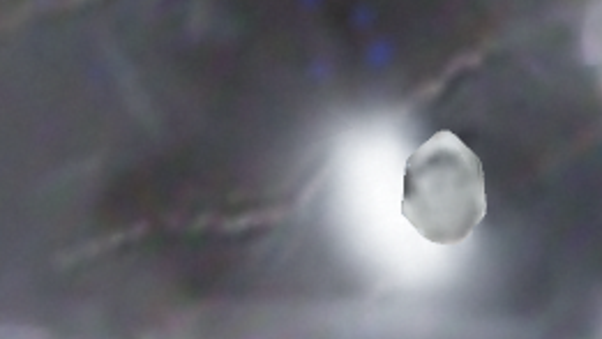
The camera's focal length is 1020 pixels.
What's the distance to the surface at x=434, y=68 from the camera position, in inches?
Around 6.6 inches
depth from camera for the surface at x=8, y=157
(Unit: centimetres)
Around 17.7 centimetres
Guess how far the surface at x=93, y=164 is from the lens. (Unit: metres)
Around 0.176 metres
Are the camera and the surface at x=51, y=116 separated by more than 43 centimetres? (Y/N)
N
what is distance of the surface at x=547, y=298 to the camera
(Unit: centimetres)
Around 17.6 centimetres
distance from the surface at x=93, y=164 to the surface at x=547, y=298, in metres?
Around 0.082 metres
